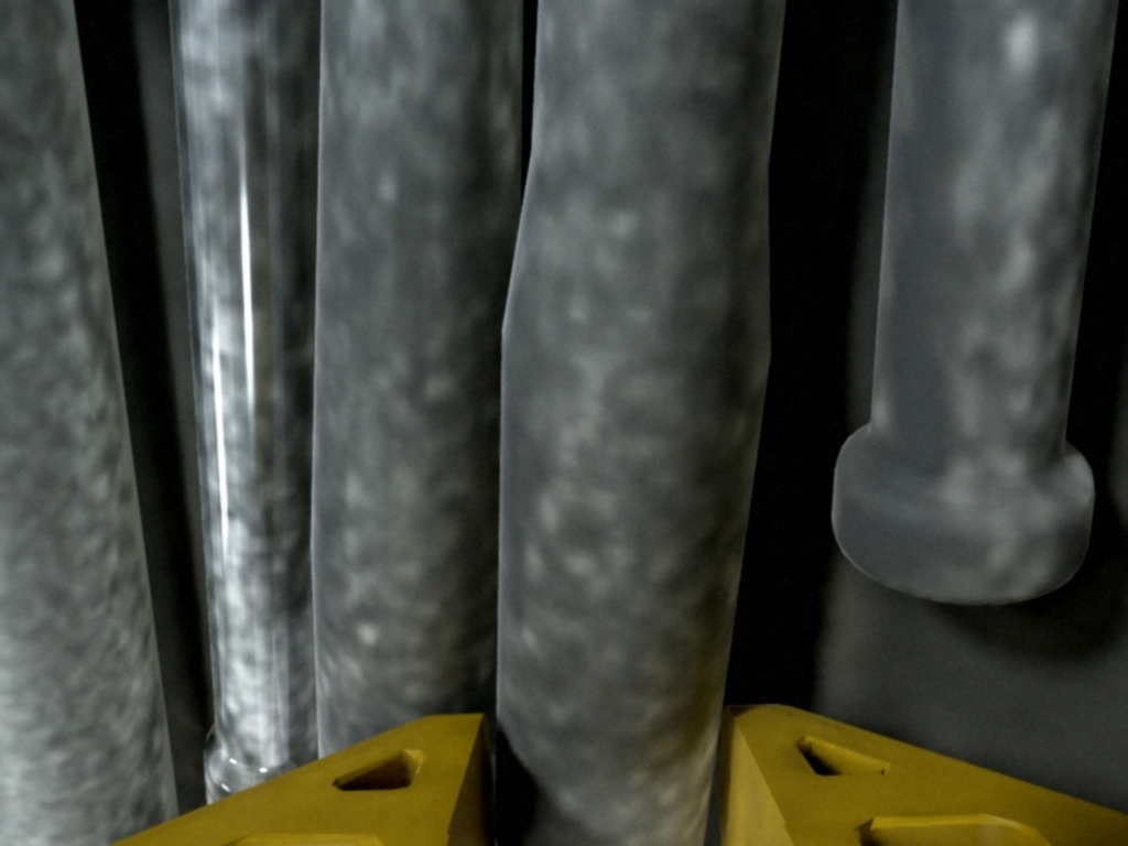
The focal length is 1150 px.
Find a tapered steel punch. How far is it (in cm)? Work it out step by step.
Position in the image: (631, 429)
Edges: (501, 416), (760, 428)
Size in pixels = √((760 - 501)² + (428 - 416)²) = 259 px
Physical size ≈ 1.7 cm
Depth = focal length · physical size / size in pixels = 1150 · 1.7 / 259 = 7.5 cm
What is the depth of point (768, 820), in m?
0.077
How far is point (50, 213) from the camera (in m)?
0.083
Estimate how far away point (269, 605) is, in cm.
10.3
